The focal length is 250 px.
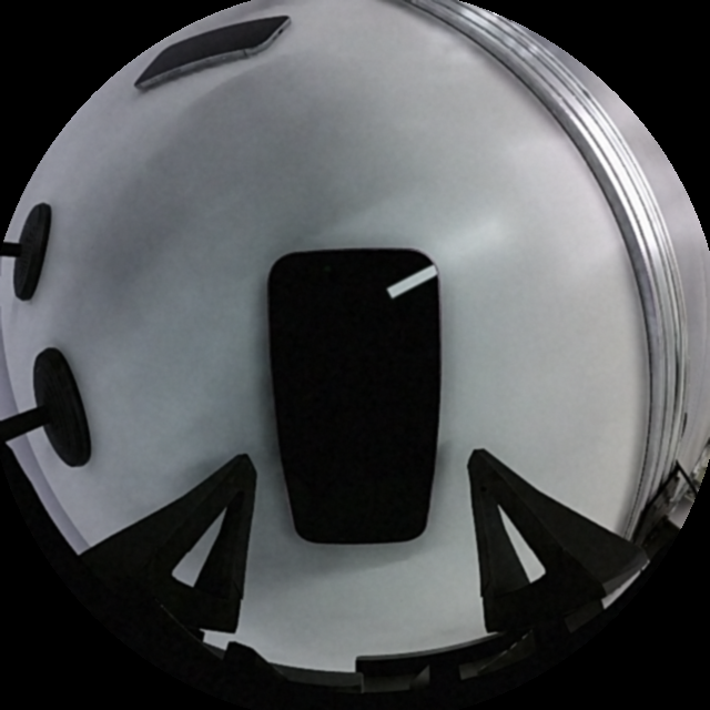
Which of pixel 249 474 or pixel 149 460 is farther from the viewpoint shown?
pixel 149 460

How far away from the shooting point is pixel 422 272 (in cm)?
9.6

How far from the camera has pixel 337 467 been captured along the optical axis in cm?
10.5

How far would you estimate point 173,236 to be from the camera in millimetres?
101

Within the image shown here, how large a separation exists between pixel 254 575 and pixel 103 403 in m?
0.169

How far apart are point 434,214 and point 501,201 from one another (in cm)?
4.1

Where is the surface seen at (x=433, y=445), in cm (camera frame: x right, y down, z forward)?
(3.4, 4.0, 10.4)

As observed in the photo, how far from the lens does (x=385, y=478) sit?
10.6 cm

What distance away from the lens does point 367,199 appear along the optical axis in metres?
0.099

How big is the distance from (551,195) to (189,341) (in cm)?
21.3

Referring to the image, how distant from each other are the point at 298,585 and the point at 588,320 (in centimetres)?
26.4

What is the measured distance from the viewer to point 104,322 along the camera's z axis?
0.108 metres

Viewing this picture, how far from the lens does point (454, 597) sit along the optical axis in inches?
5.30

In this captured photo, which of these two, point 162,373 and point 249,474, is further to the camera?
point 162,373

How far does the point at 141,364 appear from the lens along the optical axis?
11.1cm

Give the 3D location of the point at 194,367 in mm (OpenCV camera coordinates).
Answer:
(-80, 6, 110)
